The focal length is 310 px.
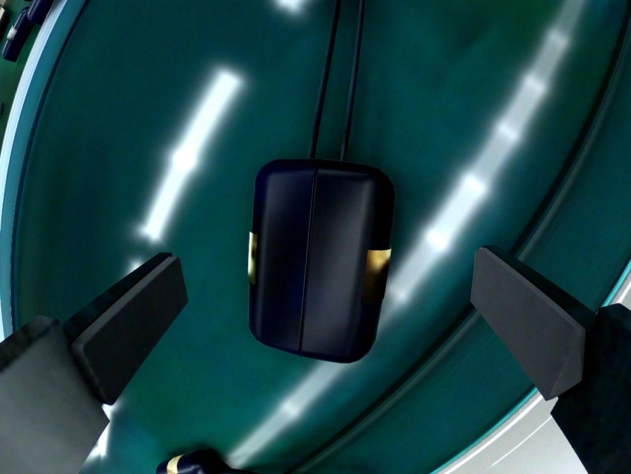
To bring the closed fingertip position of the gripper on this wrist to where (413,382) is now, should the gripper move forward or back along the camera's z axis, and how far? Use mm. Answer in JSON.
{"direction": "forward", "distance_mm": 57}

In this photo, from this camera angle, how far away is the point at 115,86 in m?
0.176

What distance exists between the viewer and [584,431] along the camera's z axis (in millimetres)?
29

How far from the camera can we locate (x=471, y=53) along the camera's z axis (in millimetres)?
115

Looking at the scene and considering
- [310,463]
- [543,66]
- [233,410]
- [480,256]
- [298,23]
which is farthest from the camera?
[233,410]

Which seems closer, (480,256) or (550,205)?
(480,256)

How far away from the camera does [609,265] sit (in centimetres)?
10.0

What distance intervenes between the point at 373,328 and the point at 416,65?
12.2 cm

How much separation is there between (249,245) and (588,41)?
21.1cm

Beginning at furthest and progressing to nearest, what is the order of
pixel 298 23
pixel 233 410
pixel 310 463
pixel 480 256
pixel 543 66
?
pixel 233 410 → pixel 310 463 → pixel 298 23 → pixel 543 66 → pixel 480 256

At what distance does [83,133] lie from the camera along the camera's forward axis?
7.53 inches

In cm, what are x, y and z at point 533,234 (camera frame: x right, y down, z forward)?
(9.6, -0.1, 11.1)

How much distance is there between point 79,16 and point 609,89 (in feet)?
1.368

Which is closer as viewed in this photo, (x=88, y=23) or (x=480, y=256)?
(x=480, y=256)

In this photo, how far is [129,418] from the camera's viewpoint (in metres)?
0.226

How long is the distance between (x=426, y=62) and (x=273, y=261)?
0.381 ft

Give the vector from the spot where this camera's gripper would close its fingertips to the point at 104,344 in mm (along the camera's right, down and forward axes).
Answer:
(-41, 8, -35)

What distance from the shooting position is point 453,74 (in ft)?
0.390

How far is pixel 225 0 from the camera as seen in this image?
0.144 metres

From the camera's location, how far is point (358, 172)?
11.3 cm

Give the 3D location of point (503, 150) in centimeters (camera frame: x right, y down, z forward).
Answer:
(8.6, -3.9, 11.8)

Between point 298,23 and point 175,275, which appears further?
point 298,23

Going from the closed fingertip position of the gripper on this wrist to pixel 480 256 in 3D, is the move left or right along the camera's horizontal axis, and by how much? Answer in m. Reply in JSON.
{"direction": "right", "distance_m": 0.040}

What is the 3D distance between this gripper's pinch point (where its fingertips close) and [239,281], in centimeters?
9.8

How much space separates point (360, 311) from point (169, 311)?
0.075m

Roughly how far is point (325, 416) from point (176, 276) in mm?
137

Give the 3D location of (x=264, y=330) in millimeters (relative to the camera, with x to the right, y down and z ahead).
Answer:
(-23, 42, 131)
